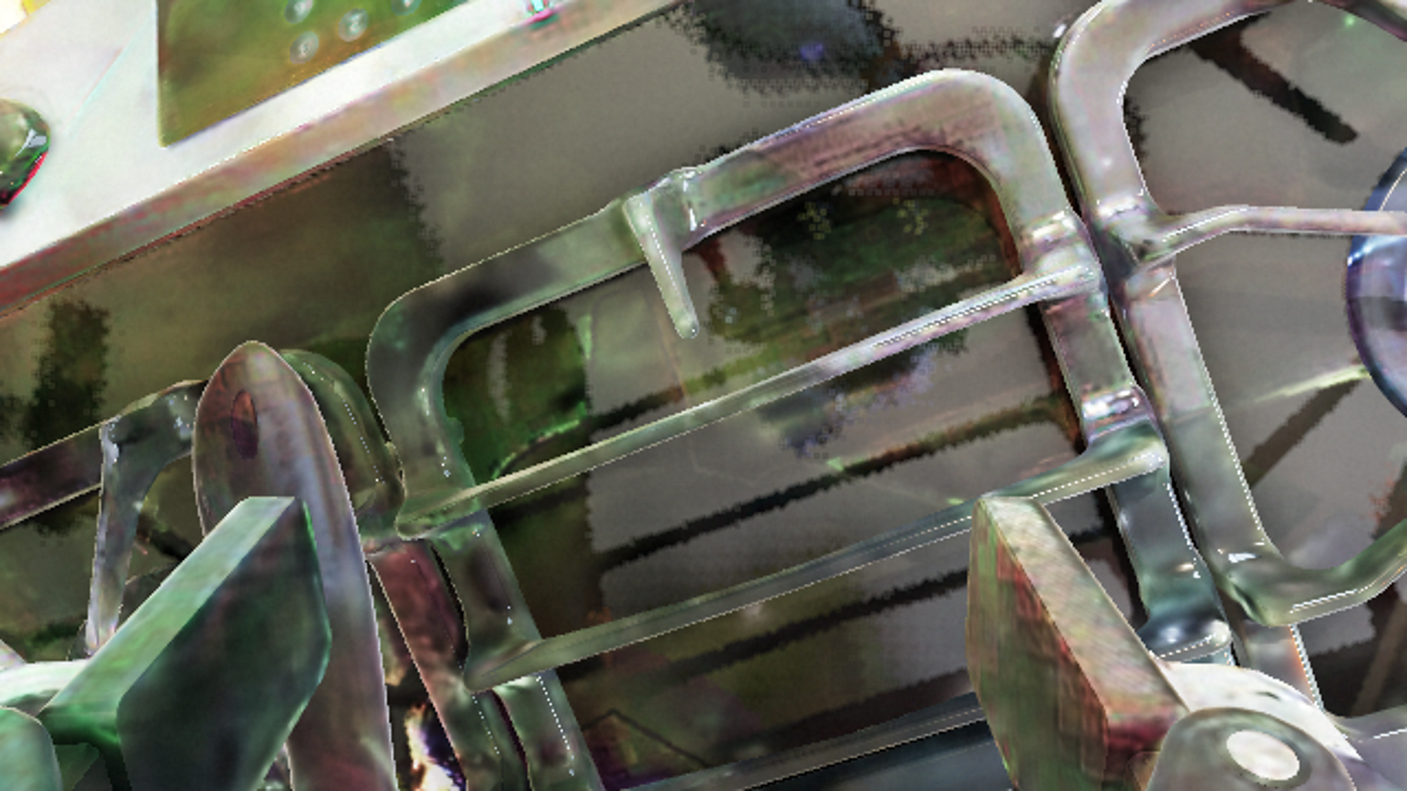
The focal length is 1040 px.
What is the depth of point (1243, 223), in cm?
24.9
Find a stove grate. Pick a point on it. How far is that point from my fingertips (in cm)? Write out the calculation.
Where the fingertips would meet: at (645, 540), depth ≈ 12.2 cm
Stove grate: at (1029, 179), depth ≈ 27.9 cm
Forward = object depth − fingertip depth = 27.9 − 12.2 = 15.7 cm
Right of the fingertips ≈ 9.4 cm
Down from the fingertips ≈ -7.5 cm
Distance = √(forward² + right² + down²) = √(15.7² + 9.4² + (-7.5)²) = 19.8 cm
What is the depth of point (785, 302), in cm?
32.2
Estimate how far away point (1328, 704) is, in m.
0.317
